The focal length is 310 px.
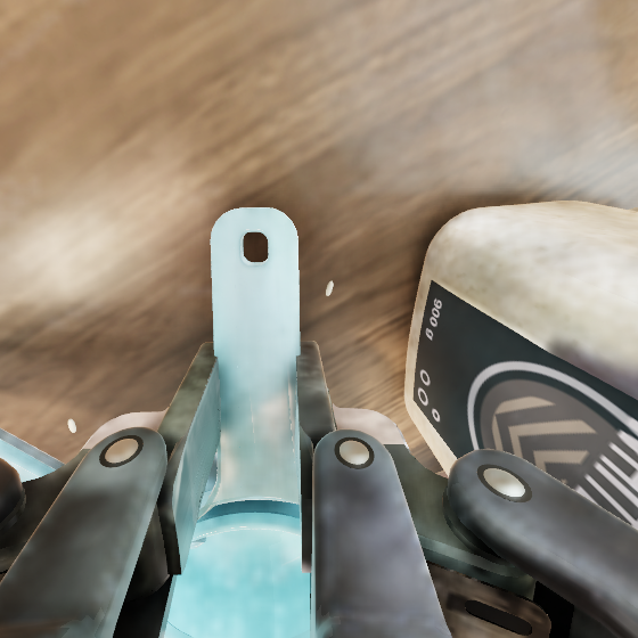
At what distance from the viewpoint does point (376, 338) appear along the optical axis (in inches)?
5.24

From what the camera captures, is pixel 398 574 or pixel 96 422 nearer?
pixel 398 574

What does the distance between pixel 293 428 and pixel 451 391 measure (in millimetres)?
56

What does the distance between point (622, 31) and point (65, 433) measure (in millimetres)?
233

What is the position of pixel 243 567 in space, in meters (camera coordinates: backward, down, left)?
(-0.129, 0.090, 0.031)

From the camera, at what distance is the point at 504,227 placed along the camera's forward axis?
0.092 m

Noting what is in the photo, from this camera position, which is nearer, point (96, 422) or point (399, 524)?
point (399, 524)

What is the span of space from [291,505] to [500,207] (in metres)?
0.112

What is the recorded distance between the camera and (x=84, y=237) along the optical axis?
79mm

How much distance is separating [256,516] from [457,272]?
89mm

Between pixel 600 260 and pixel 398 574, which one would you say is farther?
pixel 600 260

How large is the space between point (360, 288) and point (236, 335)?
0.056m

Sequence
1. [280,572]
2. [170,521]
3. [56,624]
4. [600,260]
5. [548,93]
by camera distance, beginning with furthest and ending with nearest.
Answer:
[280,572] > [548,93] > [600,260] > [170,521] > [56,624]

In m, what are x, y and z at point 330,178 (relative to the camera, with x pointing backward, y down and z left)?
(-0.091, -0.046, -0.003)

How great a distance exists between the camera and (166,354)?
0.108m

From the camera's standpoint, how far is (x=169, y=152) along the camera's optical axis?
0.241 ft

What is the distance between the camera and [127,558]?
0.035 m

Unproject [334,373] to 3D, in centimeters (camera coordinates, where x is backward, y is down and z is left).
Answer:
(-13.7, 2.0, -0.4)

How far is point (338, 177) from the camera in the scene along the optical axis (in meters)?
0.091

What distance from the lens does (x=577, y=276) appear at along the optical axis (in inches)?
2.88

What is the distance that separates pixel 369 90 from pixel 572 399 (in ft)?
0.296

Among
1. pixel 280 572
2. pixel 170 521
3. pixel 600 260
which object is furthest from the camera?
pixel 280 572

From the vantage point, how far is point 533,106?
98 millimetres
